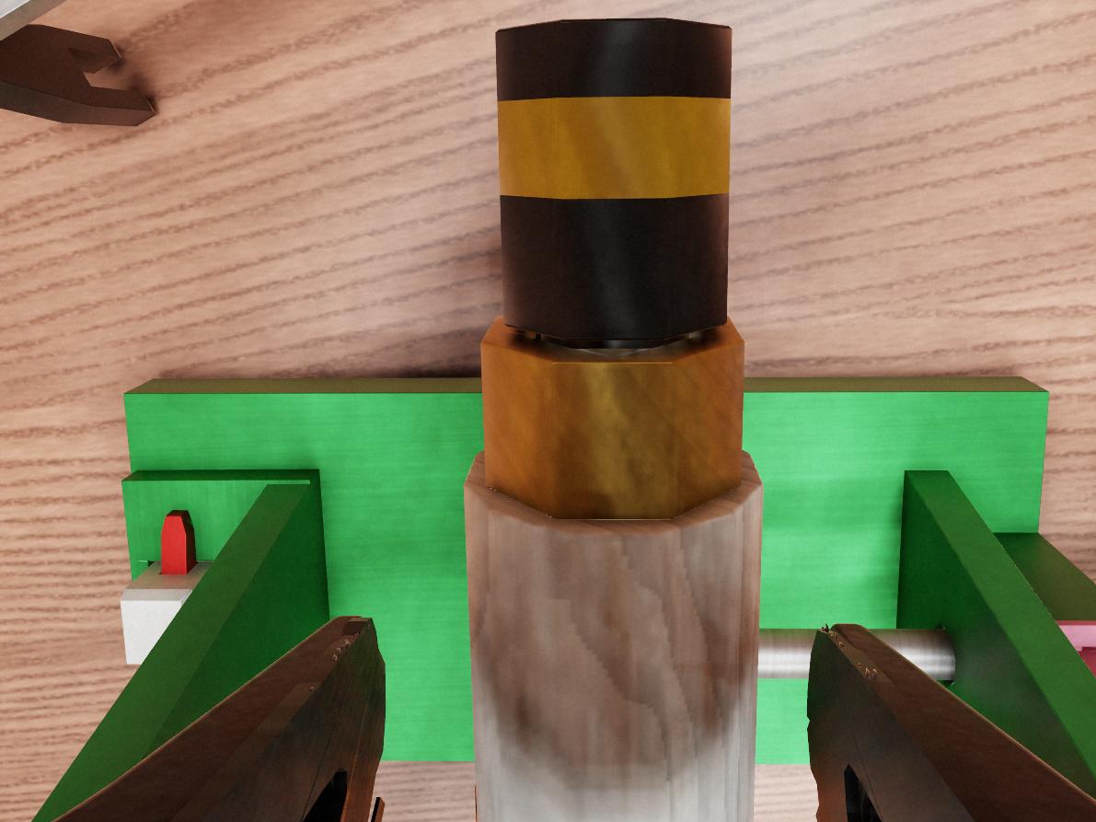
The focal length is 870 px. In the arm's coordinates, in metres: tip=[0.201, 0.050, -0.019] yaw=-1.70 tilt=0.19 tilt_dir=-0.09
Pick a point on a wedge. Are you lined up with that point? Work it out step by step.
Wedge: at (171, 542)
Going straight down, the gripper lands at: (598, 596)
Gap right in the picture ≈ -0.116 m
Gap up in the picture ≈ -0.051 m, ignoring height (the point only appears above the landing spot because of the viewpoint)
Picture right, in the arm's axes = (cos(yaw), sin(yaw)) = (cos(-1.70), sin(-1.70)) = (-0.129, -0.992)
Picture up, in the arm's axes = (-sin(yaw), cos(yaw)) = (0.992, -0.129)
Move = gap right * picture right + gap up * picture up = -0.116 * (-0.129, -0.992) + (-0.051) * (0.992, -0.129) = (-0.036, 0.122) m
Target = tip + move = (0.201, 0.050) + (-0.036, 0.122) = (0.165, 0.172) m
Length of the move = sqrt((-0.036)^2 + 0.122^2) = 0.127 m
Lined up (within 0.02 m)? 0.127 >= 0.02, so no
